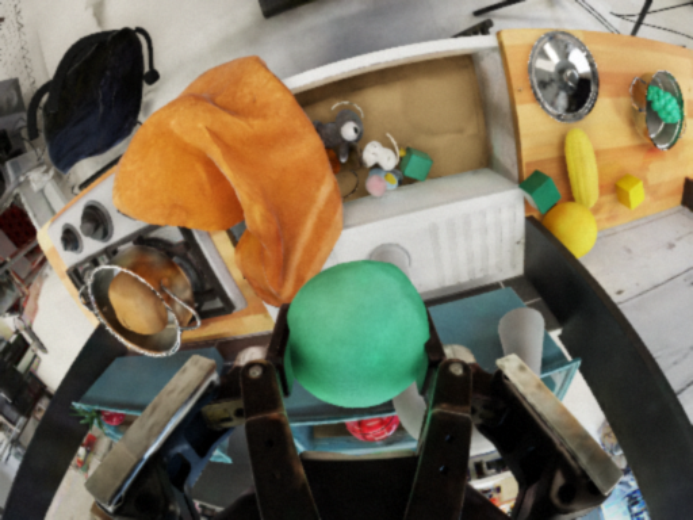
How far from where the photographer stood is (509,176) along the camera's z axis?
302mm

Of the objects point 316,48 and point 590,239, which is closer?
point 590,239

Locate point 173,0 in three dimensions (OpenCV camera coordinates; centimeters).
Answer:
(-51.2, -77.0, 53.9)

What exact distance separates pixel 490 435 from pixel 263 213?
9.02 inches

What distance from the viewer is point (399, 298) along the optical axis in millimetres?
104

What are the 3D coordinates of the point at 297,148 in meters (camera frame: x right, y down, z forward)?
(-0.047, -0.107, 0.271)

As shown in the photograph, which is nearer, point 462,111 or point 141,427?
point 141,427

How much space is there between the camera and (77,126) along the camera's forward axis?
0.571 m

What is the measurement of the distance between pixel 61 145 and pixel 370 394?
1.068 meters

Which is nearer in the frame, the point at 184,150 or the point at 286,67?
the point at 184,150

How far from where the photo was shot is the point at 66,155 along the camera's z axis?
58.7cm

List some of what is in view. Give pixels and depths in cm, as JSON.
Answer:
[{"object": "green ball", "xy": [343, 332], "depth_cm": 9.6}, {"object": "small steel pot", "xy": [653, 122], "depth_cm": 20.4}, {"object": "steel pot lid", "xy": [567, 99], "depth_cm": 21.3}, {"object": "large steel pot", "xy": [152, 272], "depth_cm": 25.0}, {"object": "orange towel", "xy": [259, 157], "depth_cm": 26.1}]

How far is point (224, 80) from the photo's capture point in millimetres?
256

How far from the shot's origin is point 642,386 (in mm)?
117

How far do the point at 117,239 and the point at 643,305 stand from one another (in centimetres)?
59.6

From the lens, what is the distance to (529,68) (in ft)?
0.667

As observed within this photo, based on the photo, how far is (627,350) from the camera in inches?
5.41

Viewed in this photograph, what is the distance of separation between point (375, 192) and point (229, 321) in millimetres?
257
